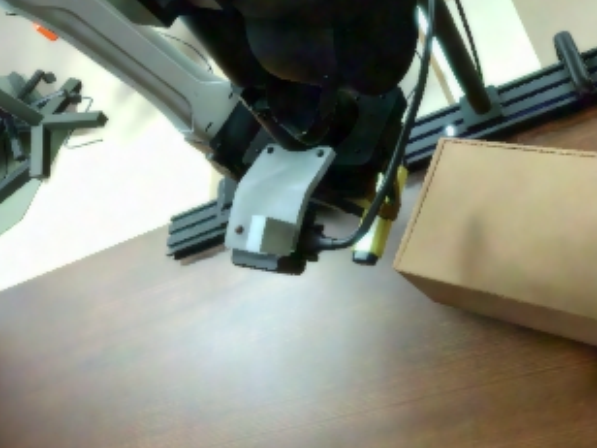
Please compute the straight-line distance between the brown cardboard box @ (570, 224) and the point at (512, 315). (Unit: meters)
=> 0.102
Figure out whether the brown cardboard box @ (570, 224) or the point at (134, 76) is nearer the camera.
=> brown cardboard box @ (570, 224)
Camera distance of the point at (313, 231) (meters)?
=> 0.309
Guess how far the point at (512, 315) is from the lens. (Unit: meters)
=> 0.440
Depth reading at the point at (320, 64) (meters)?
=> 0.221
